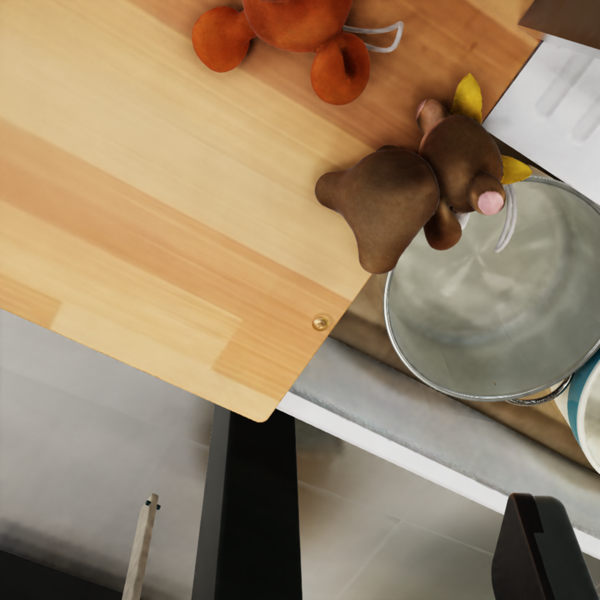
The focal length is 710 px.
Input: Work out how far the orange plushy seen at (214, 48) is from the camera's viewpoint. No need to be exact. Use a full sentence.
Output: The orange plushy seen at (214, 48) appears at a camera distance of 9 inches.
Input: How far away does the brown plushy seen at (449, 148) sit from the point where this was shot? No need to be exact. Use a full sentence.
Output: Along the camera's viewing axis, the brown plushy seen at (449, 148) is 9 inches out.
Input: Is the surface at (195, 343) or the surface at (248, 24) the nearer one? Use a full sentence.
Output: Weighing the surface at (195, 343) against the surface at (248, 24) for camera distance, the nearer is the surface at (248, 24).
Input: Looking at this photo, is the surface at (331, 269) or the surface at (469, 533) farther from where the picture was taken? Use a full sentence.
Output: Between the surface at (469, 533) and the surface at (331, 269), the one that lies farther from the camera is the surface at (469, 533).
